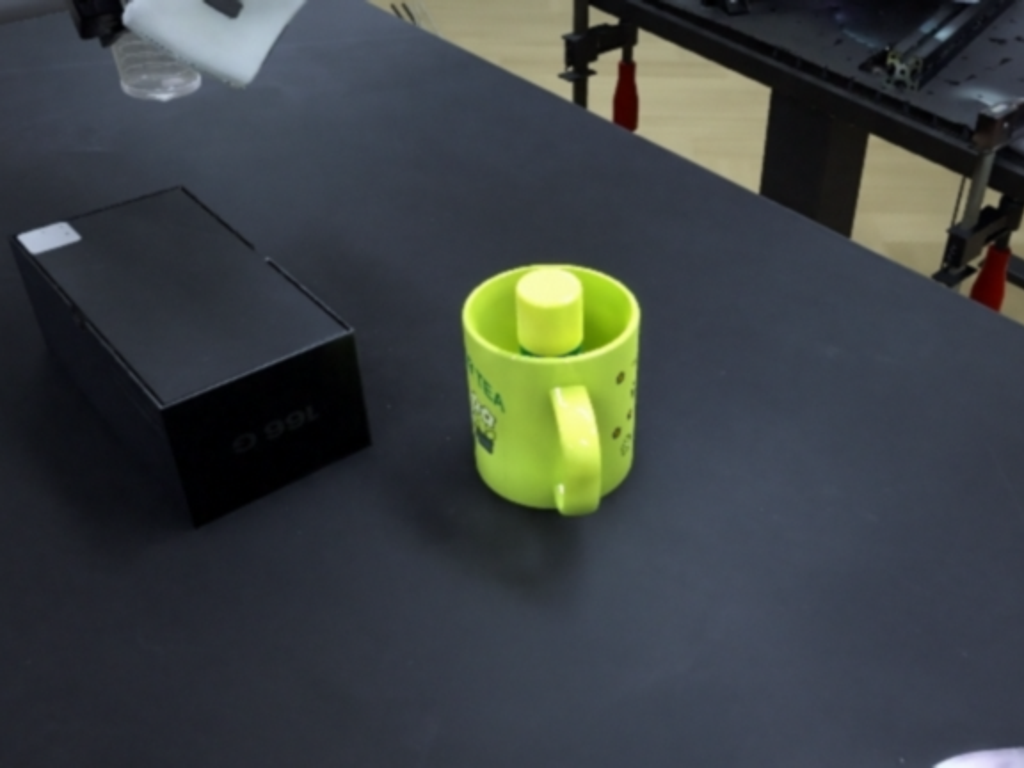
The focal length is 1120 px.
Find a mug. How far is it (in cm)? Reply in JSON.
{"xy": [587, 409], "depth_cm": 50.9}
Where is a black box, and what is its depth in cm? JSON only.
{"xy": [280, 425], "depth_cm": 55.3}
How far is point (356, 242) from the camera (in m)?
0.77
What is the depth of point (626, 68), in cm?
124.8
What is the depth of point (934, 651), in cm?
50.6
